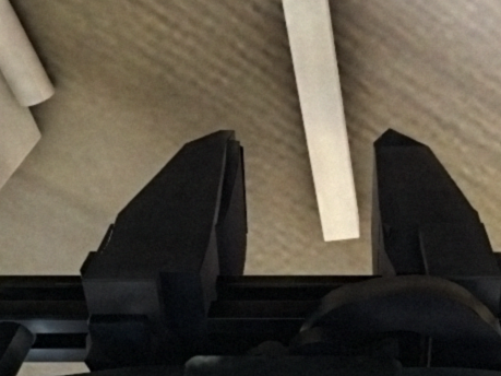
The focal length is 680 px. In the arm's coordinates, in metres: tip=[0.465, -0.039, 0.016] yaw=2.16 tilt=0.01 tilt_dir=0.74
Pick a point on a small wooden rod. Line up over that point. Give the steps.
Small wooden rod: pixel (4, 47)
Where the gripper would land: (311, 124)
Offset right in the image ≈ -0.071 m
Offset up in the image ≈ 0.020 m
Image right, in the arm's axes = (cos(yaw), sin(yaw)) = (cos(2.16), sin(2.16)) = (-0.556, 0.831)
Image up, in the arm's axes = (-sin(yaw), cos(yaw)) = (-0.831, -0.556)
Move = offset right × image right + offset up × image up = -0.071 × (-0.556, 0.831) + 0.020 × (-0.831, -0.556) = (0.023, -0.070) m
Goal = tip + move = (0.465, -0.039) + (0.023, -0.070) = (0.488, -0.109) m
Distance to move = √(0.023² + (-0.070)²) = 0.074 m
Lined up already (within 0.02 m)? 0.074 ≥ 0.02, so no
